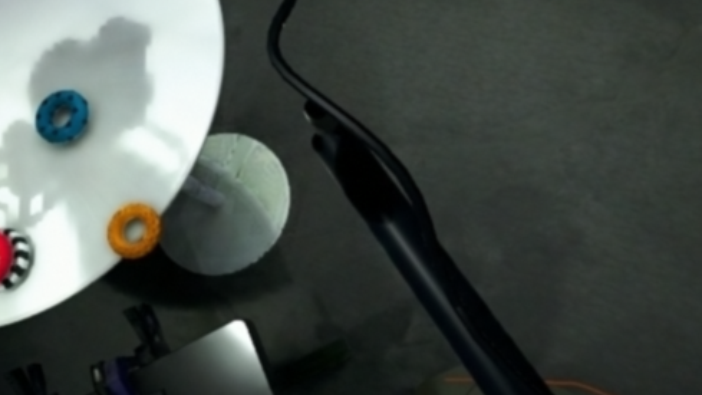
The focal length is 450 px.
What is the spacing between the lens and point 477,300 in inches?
8.65

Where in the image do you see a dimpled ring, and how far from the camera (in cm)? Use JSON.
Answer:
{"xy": [119, 217], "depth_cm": 68.6}

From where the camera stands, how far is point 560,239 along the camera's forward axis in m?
1.657

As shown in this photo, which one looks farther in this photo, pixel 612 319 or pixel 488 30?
pixel 488 30

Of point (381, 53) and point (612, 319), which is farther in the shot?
point (381, 53)

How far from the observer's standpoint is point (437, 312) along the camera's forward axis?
221 mm

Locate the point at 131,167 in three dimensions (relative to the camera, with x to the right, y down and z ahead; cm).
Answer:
(-36.9, -5.1, 72.7)

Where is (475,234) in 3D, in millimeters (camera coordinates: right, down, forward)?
(459, 136, 1692)

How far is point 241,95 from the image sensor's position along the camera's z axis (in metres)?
1.937

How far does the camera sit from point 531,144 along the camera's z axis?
174.5 centimetres

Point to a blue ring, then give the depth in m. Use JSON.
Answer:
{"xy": [73, 125], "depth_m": 0.730}

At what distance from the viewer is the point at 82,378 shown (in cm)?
173.4

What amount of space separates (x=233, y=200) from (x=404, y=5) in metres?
1.119

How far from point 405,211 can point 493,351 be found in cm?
8.5

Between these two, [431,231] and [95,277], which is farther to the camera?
[95,277]

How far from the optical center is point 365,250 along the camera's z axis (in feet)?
5.656

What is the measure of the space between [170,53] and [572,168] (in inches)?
58.28

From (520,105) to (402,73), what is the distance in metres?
0.480

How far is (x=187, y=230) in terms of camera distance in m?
1.810
